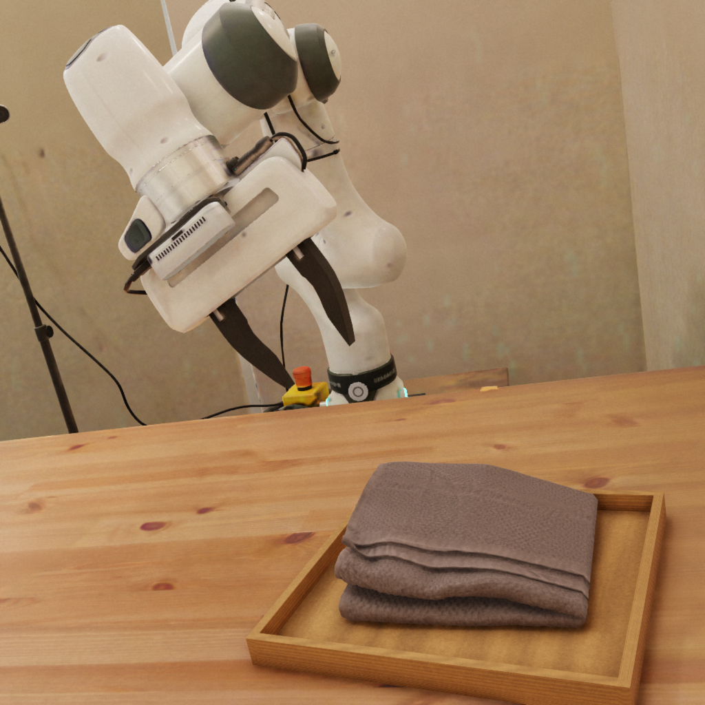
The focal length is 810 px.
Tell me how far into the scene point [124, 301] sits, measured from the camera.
It's about 1842 mm away.
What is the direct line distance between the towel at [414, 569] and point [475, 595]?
roughly 52 mm
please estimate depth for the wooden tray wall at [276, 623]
That's 669 mm.
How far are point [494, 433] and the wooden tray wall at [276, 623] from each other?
Estimated: 418 mm.
